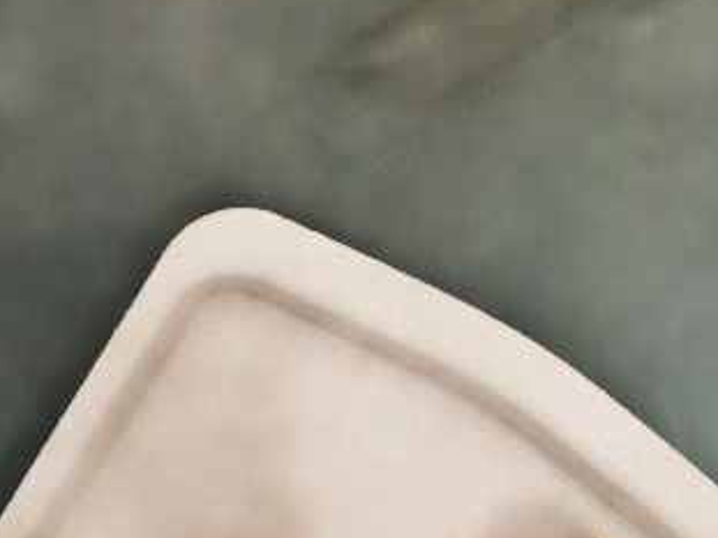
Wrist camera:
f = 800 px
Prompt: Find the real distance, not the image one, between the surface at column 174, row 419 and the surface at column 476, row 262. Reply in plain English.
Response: In the real scene, the surface at column 174, row 419 and the surface at column 476, row 262 are separated by 3.0 inches, point to point.

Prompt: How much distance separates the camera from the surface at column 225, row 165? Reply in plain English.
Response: From the viewpoint of this photo, the surface at column 225, row 165 is 6.7 inches away.

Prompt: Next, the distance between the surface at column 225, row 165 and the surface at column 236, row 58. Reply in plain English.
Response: Measured point to point, the surface at column 225, row 165 and the surface at column 236, row 58 are 0.9 inches apart.

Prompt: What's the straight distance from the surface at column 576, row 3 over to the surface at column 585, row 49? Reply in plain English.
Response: As the crow flies, the surface at column 576, row 3 to the surface at column 585, row 49 is 0.4 inches.

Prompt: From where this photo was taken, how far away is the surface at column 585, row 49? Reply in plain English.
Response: Along the camera's viewing axis, the surface at column 585, row 49 is 6.9 inches out.

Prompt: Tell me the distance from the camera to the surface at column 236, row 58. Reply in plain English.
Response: Measured from the camera, the surface at column 236, row 58 is 6.6 inches away.

